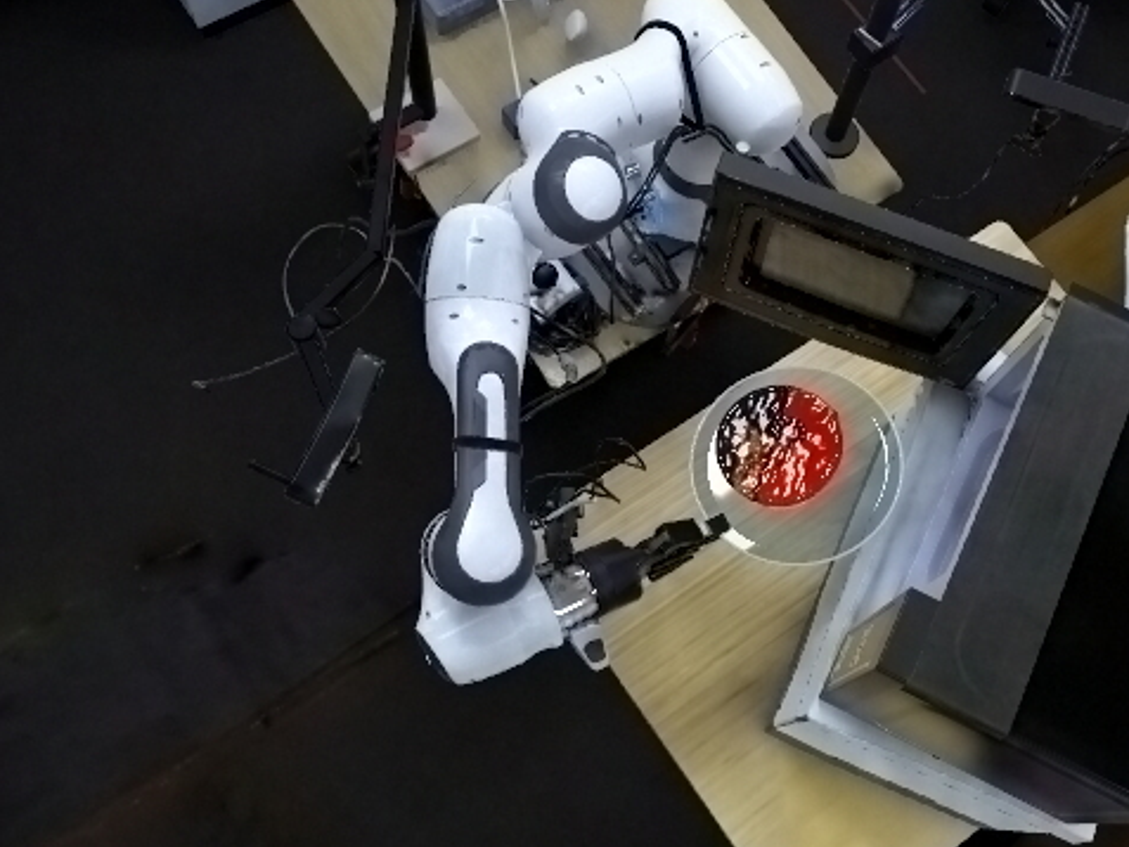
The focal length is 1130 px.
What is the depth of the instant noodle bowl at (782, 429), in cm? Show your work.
Real span ~ 14.0 cm
Edge pixels: (714, 447), (842, 447)
Apparent span = 842 - 714 = 128 px
Distance from the camera = focal length * real span / apparent span = 1130 * 14.0 / 128 = 123.6 cm
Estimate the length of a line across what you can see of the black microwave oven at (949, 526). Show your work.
Real span ~ 48.1 cm
Edge pixels: (867, 723), (1053, 279)
Apparent span = sqrt((1053 - 867)**2 + (723 - 279)**2) = 481 px
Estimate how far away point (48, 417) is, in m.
2.301
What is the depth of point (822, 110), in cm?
187.6
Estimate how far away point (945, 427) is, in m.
1.339
